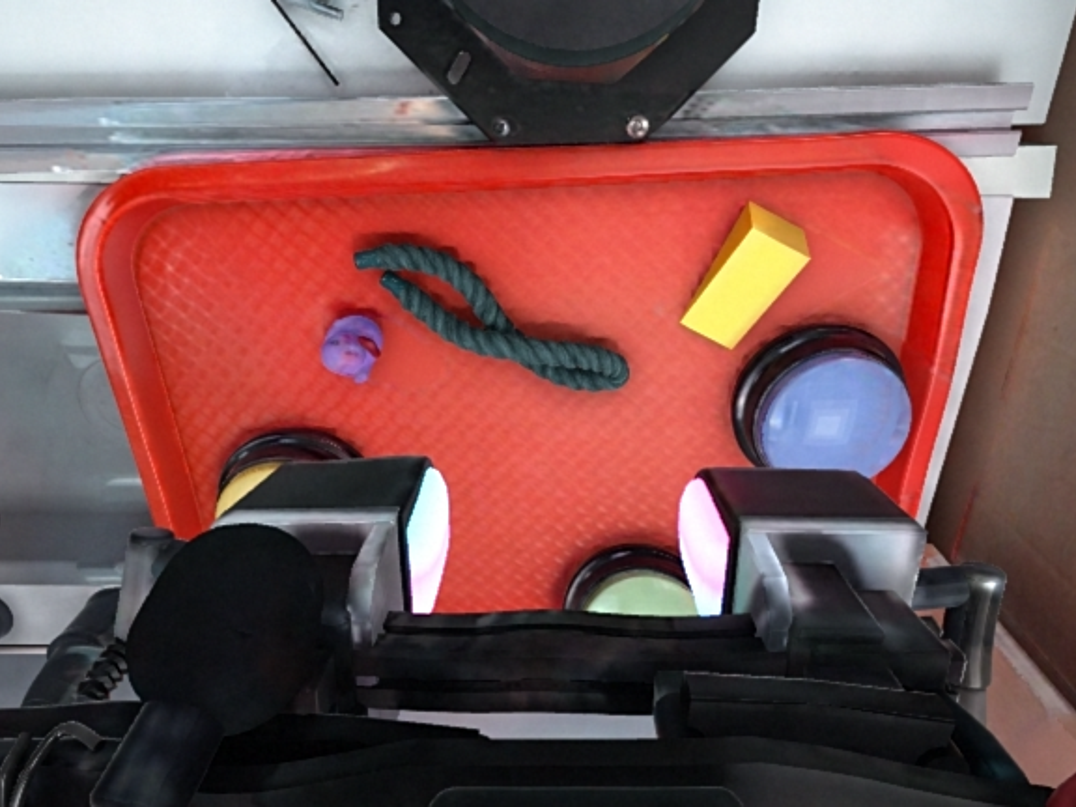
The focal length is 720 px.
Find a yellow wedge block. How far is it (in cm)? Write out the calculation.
Location: (733, 275)
Edges: (715, 341), (784, 220)
Span in the image = √((784 − 715)² + (341 − 220)²) = 139 px
Physical span ≈ 6.5 cm
Distance from the camera = focal length × physical span ÷ span in the image = 720 × 6.5 ÷ 139 = 33.7 cm
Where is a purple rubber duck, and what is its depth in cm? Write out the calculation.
Location: (357, 337)
Edges: (340, 374), (365, 317)
Span in the image = √((365 − 340)² + (374 − 317)²) = 62 px
Physical span ≈ 3.1 cm
Distance from the camera = focal length × physical span ÷ span in the image = 720 × 3.1 ÷ 62 = 36.0 cm
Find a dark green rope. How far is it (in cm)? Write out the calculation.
Location: (615, 374)
Edges: (366, 250), (605, 390)
Span in the image = √((605 − 366)² + (390 − 250)²) = 277 px
Physical span ≈ 13.2 cm
Distance from the camera = focal length × physical span ÷ span in the image = 720 × 13.2 ÷ 277 = 34.3 cm
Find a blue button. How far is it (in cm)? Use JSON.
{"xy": [821, 391], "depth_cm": 33.5}
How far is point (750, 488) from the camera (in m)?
0.118
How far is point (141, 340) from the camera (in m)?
0.356
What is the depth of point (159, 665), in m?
0.062
